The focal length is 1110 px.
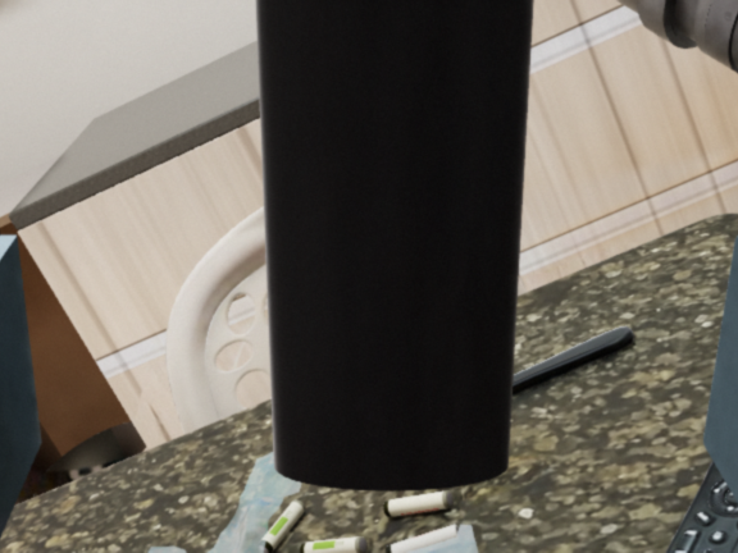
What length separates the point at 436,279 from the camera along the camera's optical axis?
6.35 inches

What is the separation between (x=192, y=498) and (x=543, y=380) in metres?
0.273

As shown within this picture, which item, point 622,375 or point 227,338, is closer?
point 622,375

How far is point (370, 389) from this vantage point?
0.551ft

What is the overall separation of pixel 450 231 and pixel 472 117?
0.017 metres

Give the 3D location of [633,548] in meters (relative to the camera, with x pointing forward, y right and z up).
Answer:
(0.560, 0.132, -0.136)

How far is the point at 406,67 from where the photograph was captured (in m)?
0.149

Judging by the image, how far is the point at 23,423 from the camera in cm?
12.9

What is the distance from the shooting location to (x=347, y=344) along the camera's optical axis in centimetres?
16.5

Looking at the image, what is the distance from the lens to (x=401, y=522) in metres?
0.667

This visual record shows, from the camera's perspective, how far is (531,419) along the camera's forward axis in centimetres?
70.9

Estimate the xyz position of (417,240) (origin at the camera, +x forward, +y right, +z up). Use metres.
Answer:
(0.159, 0.007, 0.005)

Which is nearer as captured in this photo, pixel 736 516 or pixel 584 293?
pixel 736 516

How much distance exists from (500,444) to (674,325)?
587 millimetres

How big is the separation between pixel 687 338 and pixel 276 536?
291 mm

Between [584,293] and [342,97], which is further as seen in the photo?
[584,293]

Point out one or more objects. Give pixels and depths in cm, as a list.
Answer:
- black handle [598,348]: 73.4 cm
- black remote back cover [413,176]: 15.5 cm
- white green battery [282,525]: 70.7 cm

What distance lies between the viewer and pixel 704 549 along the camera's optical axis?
0.516m
